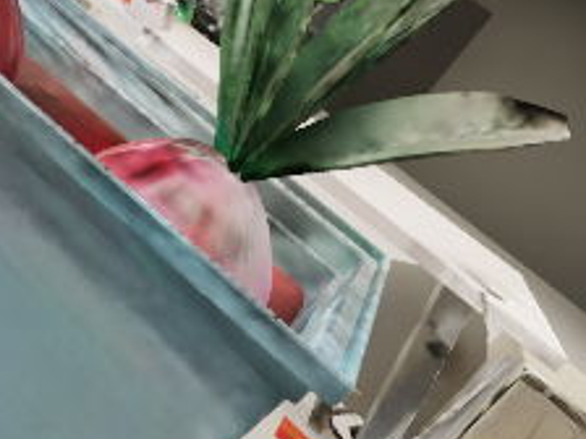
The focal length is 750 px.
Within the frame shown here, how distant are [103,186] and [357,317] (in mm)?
64

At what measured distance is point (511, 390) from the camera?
1520 millimetres

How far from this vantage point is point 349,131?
15.6 centimetres

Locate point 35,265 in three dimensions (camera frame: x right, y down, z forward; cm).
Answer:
(-4.7, 0.9, 13.3)

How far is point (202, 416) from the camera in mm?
131

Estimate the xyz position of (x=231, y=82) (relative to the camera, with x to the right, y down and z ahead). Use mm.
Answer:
(-13, -29, 156)

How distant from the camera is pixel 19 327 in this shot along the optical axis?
13.6 cm

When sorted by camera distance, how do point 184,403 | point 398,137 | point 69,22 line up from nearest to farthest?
point 184,403 < point 398,137 < point 69,22

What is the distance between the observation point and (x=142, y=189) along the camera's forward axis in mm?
143

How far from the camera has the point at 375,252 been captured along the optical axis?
0.213 m

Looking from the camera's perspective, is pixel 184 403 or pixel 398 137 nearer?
pixel 184 403

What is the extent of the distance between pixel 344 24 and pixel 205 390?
0.075 metres

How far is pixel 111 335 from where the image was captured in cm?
13.2

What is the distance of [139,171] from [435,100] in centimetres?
6.1

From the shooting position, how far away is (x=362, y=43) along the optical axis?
0.141 meters

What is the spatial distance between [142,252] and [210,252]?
0.021 metres

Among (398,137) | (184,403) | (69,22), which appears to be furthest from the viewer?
(69,22)

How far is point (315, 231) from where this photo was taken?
0.211 meters

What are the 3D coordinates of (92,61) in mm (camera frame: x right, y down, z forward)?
(-59, -47, 214)

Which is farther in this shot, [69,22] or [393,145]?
[69,22]

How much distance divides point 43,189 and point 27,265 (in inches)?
0.59
